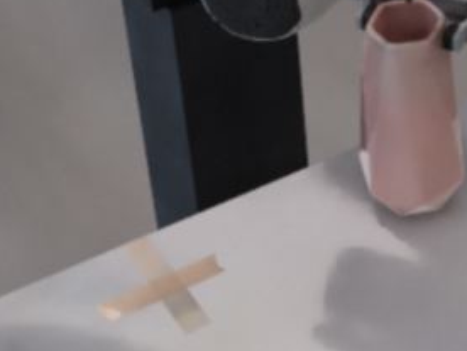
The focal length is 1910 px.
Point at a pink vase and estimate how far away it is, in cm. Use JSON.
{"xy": [405, 63], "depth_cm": 159.8}
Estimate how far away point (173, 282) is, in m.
1.665
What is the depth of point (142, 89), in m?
2.127
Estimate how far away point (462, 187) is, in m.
1.744
